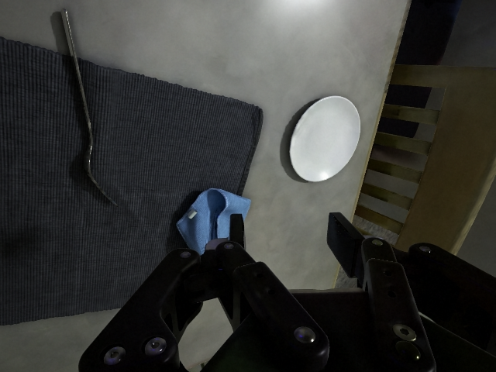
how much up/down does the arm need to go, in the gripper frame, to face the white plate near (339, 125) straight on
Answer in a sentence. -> Shift 36 mm up to line up.
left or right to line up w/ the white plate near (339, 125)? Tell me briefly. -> right
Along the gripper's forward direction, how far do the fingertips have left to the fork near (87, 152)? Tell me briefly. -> 140 mm along the approach axis.
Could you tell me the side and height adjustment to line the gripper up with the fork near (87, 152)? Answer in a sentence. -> 187 mm to the left and 21 mm up should do it.
